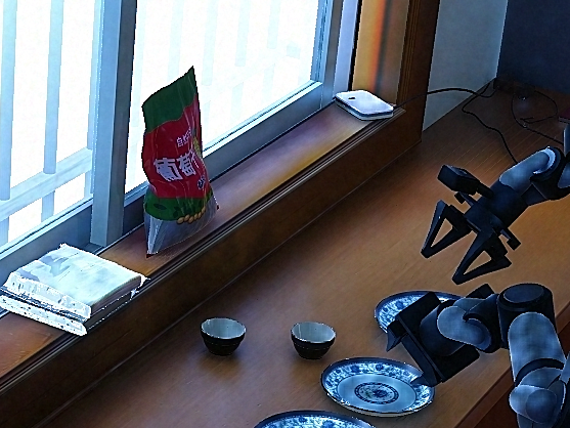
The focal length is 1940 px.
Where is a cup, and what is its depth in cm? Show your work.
Location: (318, 341)
Edge pixels: (290, 336), (332, 344)
Size in pixels = sqrt((332 - 290)^2 + (344 - 336)^2) = 43 px
Actual size ≈ 5.8 cm
Distance from the camera = focal length * actual size / size in pixels = 1940 * 5.8 / 43 = 261.7 cm
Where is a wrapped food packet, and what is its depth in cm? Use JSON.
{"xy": [78, 272], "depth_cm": 249.8}
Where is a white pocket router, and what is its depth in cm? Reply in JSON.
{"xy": [364, 100], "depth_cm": 322.6}
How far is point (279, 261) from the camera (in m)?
2.90
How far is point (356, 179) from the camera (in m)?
3.16
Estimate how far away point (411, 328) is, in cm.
238.3
